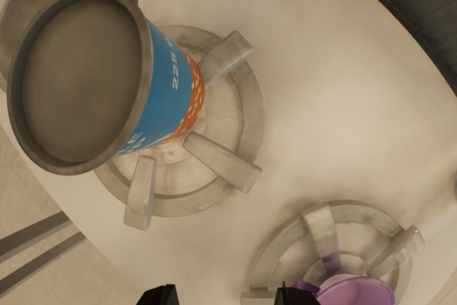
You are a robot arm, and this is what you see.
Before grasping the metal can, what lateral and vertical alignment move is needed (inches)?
1.6 inches to the left, 3.8 inches up.
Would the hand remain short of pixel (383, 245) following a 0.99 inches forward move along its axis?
Yes.
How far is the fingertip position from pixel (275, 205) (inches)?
3.3 inches.
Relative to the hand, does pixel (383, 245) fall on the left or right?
Right.
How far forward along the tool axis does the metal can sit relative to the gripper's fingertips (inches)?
0.5 inches.
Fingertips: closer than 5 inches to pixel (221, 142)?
Yes.
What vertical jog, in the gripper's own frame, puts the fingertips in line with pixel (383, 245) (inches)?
1.0 inches down.
